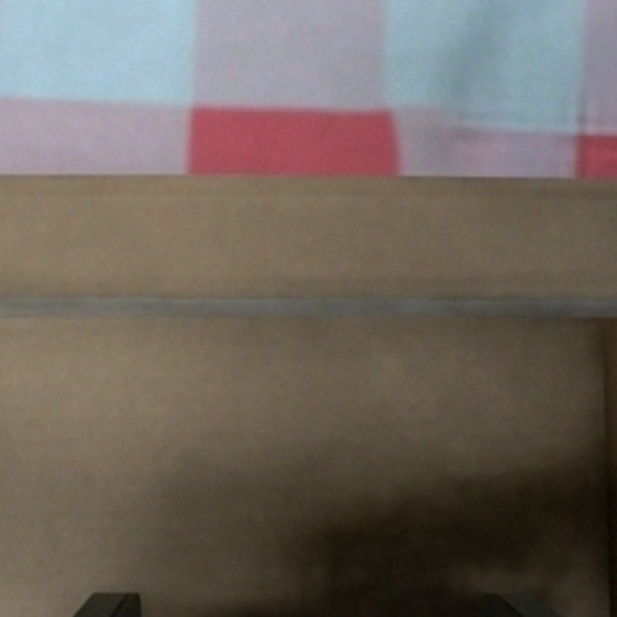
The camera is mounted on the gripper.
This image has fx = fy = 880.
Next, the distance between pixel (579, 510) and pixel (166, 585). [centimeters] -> Roughly 8.6 cm.
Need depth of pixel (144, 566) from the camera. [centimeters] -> Roughly 17.9 cm.
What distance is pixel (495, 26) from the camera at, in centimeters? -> Roughly 18.7 cm.
